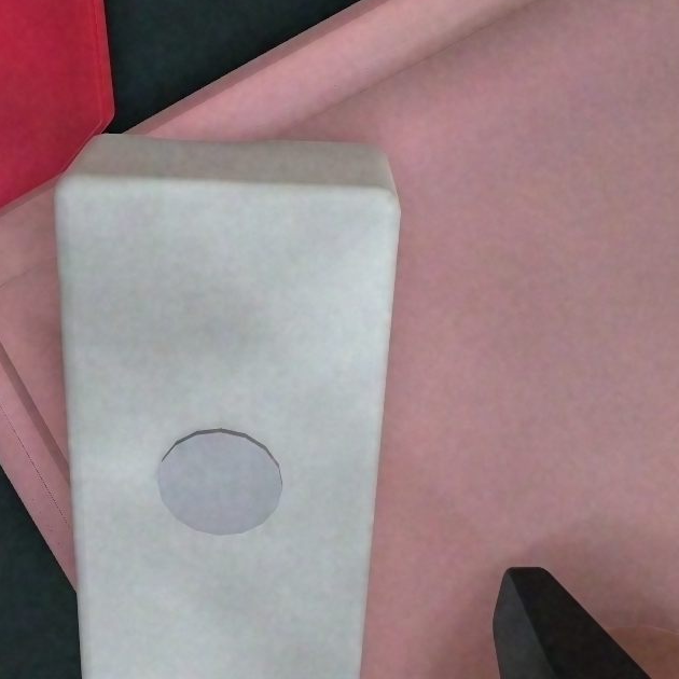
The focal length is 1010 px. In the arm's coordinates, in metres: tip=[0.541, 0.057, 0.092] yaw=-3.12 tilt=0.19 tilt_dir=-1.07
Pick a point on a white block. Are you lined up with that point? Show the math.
White block: pixel (209, 546)
Going straight down, the gripper lands at: (229, 505)
Offset right in the image ≈ -0.002 m
Offset up in the image ≈ -0.008 m
Image right, in the arm's axes = (cos(yaw), sin(yaw)) = (cos(-3.12), sin(-3.12)) = (-1.000, -0.022)
Image up, in the arm's axes = (-sin(yaw), cos(yaw)) = (0.022, -1.000)
Move = offset right × image right + offset up × image up = -0.002 × (-1.000, -0.022) + (-0.008) × (0.022, -1.000) = (0.002, 0.008) m
Goal = tip + move = (0.541, 0.057) + (0.002, 0.008) = (0.543, 0.065) m
Length of the move = √(0.002² + 0.008²) = 0.008 m
Lined up (within 0.02 m)? 0.008 < 0.02, so yes
